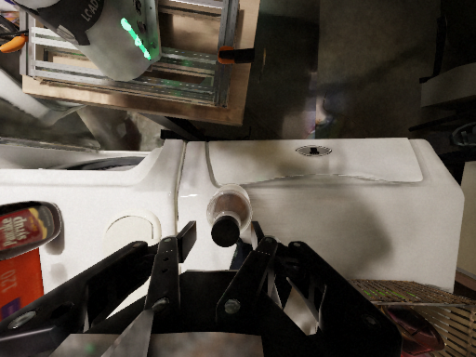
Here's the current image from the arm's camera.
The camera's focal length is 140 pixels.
the bottle at pixel x=242, y=207 lateral offset from jaws:
right 2.0 centimeters
the point at x=119, y=66 offset from gripper (L/R):
left 23.4 centimeters
gap fingertips the white appliance at pixel x=321, y=155:
33.5 centimeters
